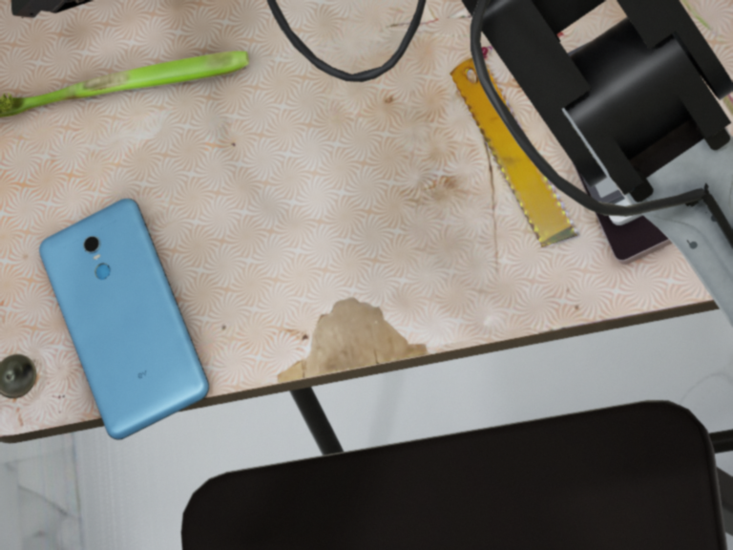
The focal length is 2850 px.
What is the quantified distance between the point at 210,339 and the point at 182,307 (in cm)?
3.0

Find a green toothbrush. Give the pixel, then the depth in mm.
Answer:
[182, 68], 1902 mm

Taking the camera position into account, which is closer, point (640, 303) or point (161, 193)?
point (640, 303)

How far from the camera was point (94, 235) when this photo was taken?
6.196ft

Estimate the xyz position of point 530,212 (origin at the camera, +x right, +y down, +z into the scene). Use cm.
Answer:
(10.4, -4.0, 181.1)

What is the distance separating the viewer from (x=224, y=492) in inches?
82.60

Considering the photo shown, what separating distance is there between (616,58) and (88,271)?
21.66 inches

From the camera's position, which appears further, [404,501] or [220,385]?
[404,501]

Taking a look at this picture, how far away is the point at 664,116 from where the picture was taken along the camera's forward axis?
4.746 ft

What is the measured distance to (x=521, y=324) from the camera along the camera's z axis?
1.794 metres

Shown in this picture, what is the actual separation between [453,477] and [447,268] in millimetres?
275

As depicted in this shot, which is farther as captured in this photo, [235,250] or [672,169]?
[235,250]

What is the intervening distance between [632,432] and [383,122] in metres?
0.318

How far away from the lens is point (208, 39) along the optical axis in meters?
1.915

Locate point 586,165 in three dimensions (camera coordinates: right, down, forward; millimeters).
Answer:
(112, -56, 1449)

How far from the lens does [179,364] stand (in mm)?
1845

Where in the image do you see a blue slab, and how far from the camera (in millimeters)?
[135,331], 1861 millimeters

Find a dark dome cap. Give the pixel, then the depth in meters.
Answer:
(21, 376), 1.882 meters

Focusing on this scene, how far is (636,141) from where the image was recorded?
1.452 metres

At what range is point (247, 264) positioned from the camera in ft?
6.105
